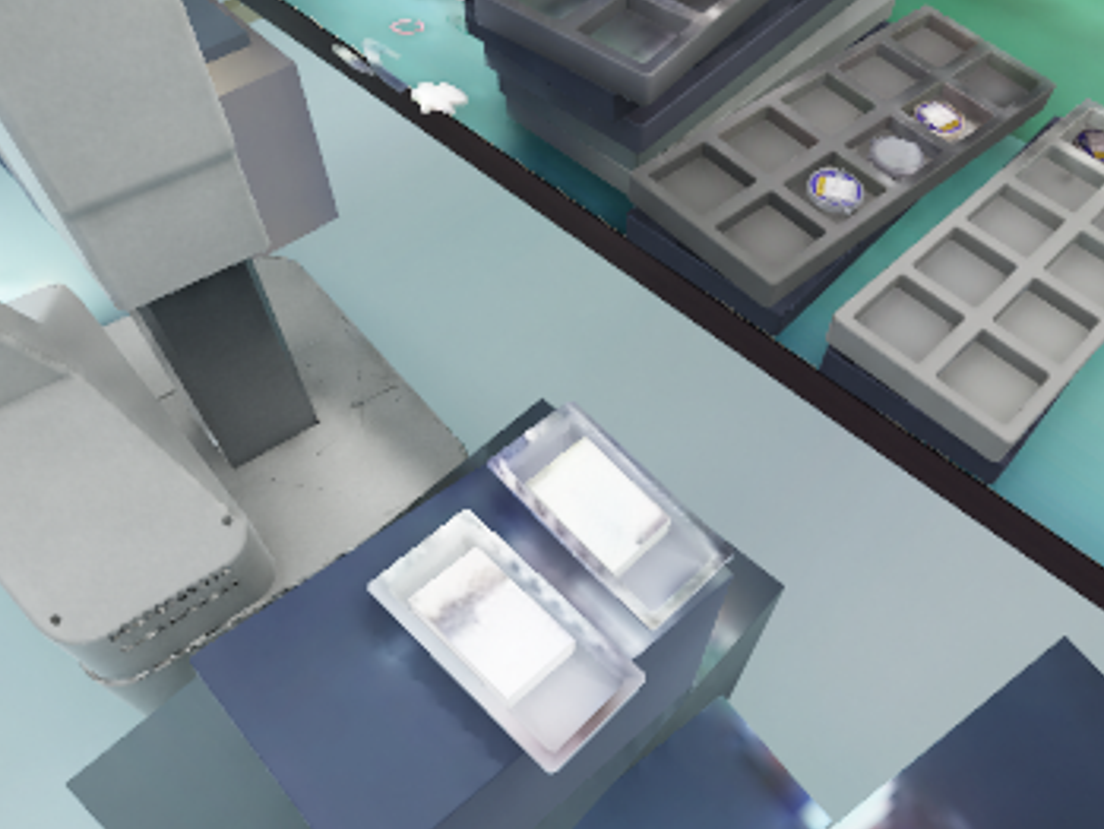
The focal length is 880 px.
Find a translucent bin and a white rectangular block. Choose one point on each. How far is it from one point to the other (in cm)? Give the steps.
Translucent bin: pixel (596, 691), depth ≈ 60.5 cm
White rectangular block: pixel (510, 624), depth ≈ 60.0 cm
Offset across the image ≈ 7.4 cm
Depth offset = 60.5 - 60.0 = 0.5 cm
Straight-line distance = √(offset across the image² + depth offset²) = √(7.4² + 0.5²) = 7.4 cm
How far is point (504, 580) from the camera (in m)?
0.62
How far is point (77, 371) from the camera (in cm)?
89.2
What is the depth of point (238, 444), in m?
1.09
